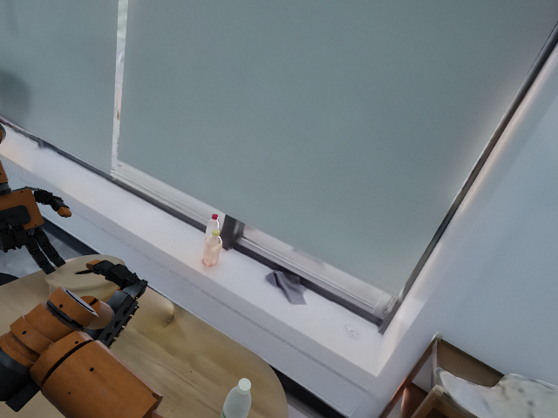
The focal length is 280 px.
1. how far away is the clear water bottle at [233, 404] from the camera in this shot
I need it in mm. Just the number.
638
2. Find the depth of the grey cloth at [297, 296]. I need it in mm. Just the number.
1390
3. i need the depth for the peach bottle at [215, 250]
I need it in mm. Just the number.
1358
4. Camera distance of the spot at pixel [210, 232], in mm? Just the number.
1465
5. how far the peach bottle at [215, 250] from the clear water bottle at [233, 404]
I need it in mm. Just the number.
787
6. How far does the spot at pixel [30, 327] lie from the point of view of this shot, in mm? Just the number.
394
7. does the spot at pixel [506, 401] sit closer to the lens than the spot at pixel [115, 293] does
No
